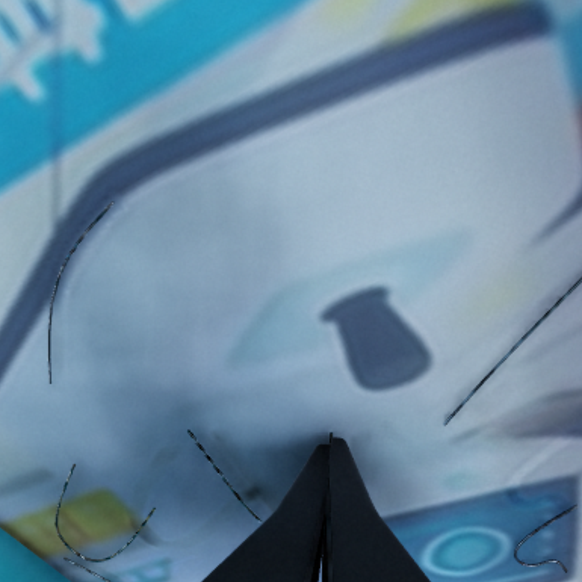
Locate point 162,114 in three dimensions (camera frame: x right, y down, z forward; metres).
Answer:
(-0.021, -0.029, 0.086)

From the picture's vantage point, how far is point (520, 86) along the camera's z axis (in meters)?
0.07

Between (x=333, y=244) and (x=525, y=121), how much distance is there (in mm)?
38

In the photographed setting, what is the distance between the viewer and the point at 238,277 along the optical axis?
0.315 ft

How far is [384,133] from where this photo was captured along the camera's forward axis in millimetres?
81

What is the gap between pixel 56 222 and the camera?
0.10 m

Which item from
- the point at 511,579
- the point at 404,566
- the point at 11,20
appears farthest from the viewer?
the point at 511,579

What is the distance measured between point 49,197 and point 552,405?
0.11 meters

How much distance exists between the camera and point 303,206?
0.09 meters

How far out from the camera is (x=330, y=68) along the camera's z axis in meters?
0.08

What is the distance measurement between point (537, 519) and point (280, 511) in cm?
7.6

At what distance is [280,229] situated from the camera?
0.09 metres

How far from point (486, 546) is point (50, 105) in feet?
0.46

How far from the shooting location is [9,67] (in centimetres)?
8.8

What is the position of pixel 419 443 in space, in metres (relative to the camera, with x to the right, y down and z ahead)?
(0.031, 0.036, 0.105)

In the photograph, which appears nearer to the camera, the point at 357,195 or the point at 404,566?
the point at 404,566

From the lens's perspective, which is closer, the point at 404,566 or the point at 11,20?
the point at 404,566

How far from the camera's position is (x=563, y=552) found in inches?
4.43

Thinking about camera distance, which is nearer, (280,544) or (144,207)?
(280,544)

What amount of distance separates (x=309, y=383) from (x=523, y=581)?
0.09m

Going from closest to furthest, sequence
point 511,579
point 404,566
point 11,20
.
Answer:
1. point 404,566
2. point 11,20
3. point 511,579

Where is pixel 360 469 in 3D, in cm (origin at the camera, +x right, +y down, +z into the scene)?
(1.8, 4.5, 11.1)

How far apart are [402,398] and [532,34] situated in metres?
0.07
